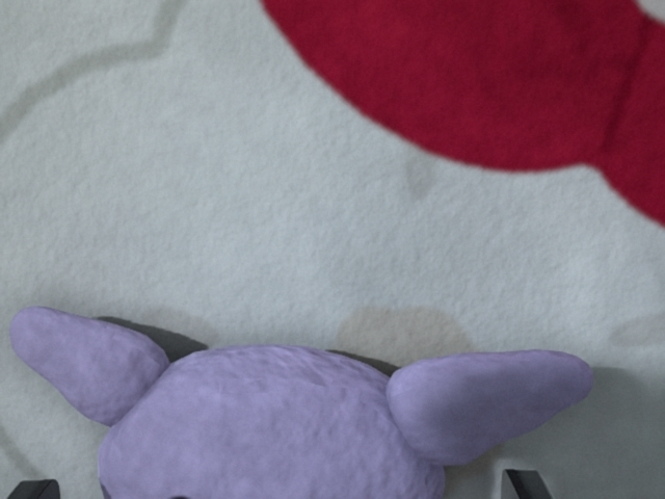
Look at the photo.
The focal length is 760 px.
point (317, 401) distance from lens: 142 mm.
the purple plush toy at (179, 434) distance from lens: 143 mm.
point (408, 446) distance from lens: 146 mm.
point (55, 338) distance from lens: 150 mm.
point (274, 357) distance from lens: 149 mm.
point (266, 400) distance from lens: 142 mm.
